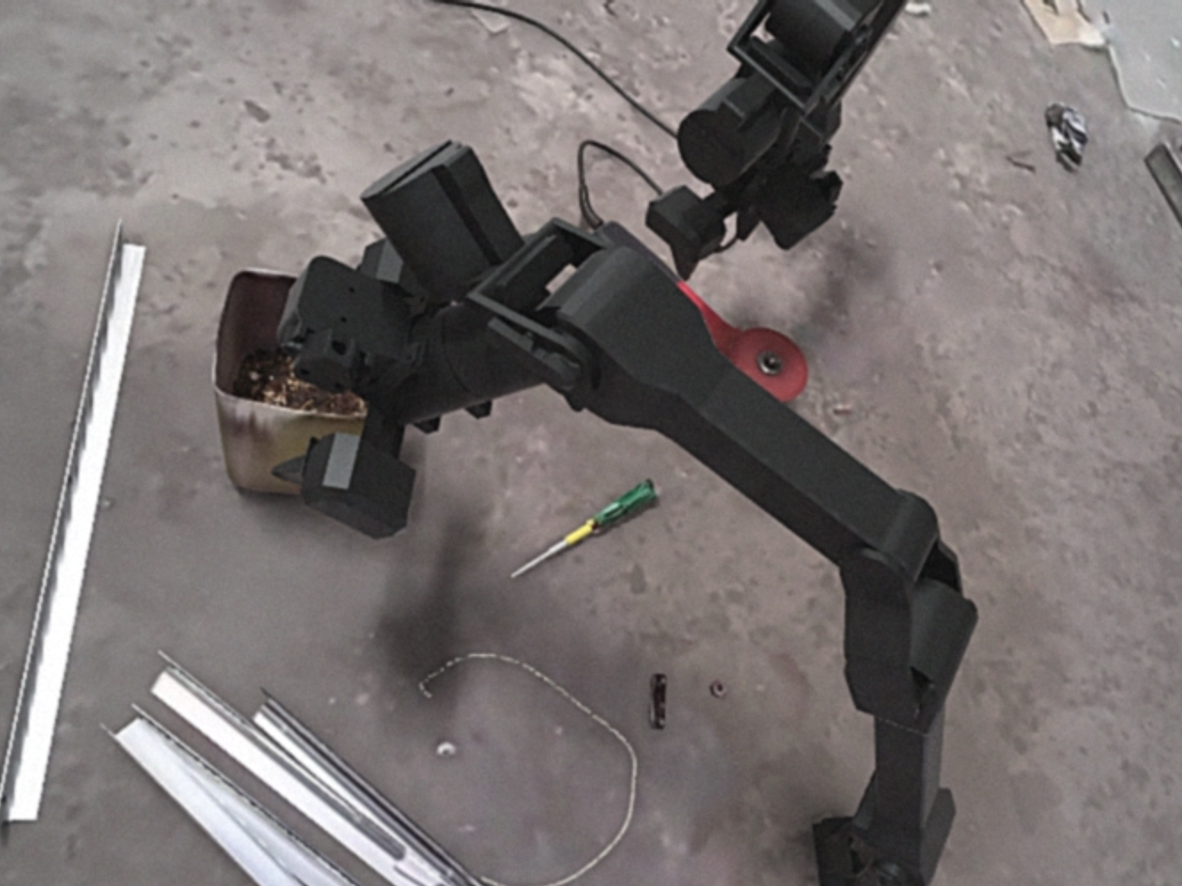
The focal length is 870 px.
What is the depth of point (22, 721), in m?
0.600
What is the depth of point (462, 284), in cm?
43.5
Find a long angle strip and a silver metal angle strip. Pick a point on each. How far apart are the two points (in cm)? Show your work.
Long angle strip: pixel (277, 771), depth ≈ 64.7 cm
Silver metal angle strip: pixel (40, 685), depth ≈ 61.4 cm
Gap in the image plane ≈ 16.8 cm
Depth gap = 64.7 - 61.4 = 3.3 cm
Straight-line distance = √(gap in the image plane² + depth gap²) = √(16.8² + 3.3²) = 17.1 cm
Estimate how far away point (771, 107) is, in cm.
64.2
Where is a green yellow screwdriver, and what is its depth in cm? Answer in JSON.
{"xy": [617, 508], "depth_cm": 82.4}
